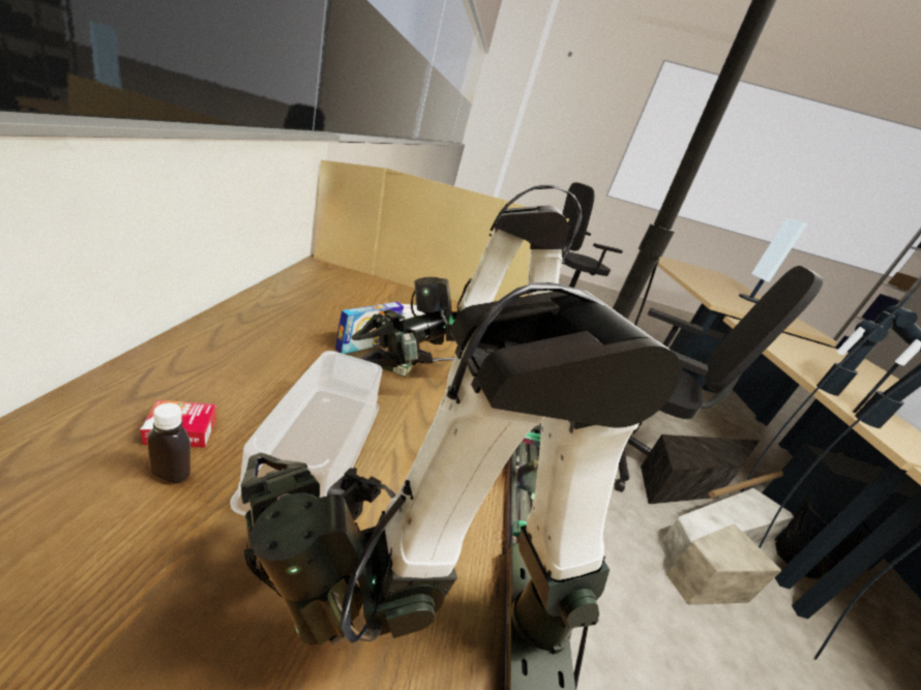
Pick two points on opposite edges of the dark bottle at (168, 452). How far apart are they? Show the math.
True size ~ 5.4 cm
Opposite edges: (148, 454), (190, 450)
Apparent size = sqrt((190 - 148)**2 + (454 - 450)**2) = 42 px
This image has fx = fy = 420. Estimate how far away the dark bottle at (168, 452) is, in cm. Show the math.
Distance from the camera = focal length * true size / apparent size = 420 * 5.4 / 42 = 54.0 cm
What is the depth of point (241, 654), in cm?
42.4
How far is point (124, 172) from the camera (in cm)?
67.0
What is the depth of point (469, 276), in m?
1.416
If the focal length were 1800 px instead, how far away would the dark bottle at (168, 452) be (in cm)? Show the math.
Distance from the camera = focal length * true size / apparent size = 1800 * 5.4 / 42 = 231.4 cm
